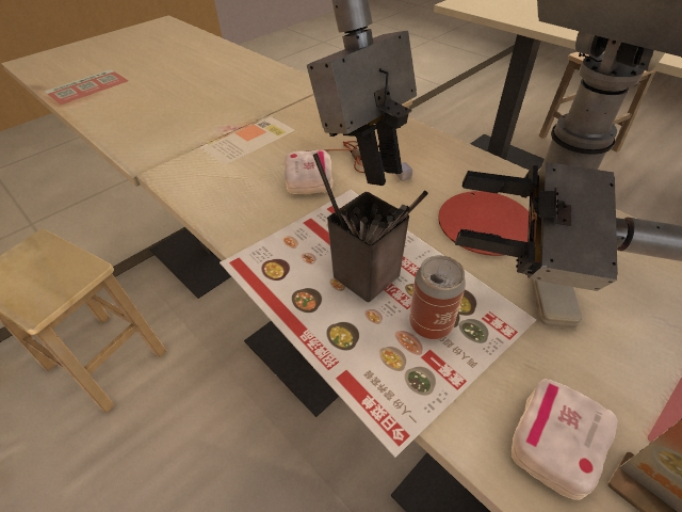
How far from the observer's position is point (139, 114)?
1114 millimetres

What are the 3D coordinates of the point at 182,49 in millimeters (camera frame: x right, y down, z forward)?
(-522, -680, 1413)

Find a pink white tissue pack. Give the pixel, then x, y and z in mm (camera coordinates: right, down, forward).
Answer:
[570,447], at (250, 208, 467)

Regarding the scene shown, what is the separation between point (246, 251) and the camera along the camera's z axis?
2.483 feet

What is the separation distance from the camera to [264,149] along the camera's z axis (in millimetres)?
985

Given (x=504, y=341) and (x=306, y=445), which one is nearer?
(x=504, y=341)

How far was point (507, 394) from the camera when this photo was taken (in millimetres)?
565

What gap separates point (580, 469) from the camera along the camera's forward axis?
0.45 m

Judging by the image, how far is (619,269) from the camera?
2.330 ft

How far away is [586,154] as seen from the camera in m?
1.04

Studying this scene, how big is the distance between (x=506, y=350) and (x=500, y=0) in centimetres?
161.3

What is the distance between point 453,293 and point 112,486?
1169mm

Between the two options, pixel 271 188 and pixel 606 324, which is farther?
pixel 271 188

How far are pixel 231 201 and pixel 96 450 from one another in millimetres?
932

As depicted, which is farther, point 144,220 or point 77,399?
point 144,220

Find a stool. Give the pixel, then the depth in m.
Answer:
(42,288), 1.112 m

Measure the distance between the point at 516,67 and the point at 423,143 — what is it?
3.764ft

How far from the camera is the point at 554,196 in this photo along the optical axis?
0.48 meters

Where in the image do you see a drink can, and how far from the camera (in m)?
[445,286], 0.541 m

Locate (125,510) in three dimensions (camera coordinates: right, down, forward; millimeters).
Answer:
(-577, 680, 1147)
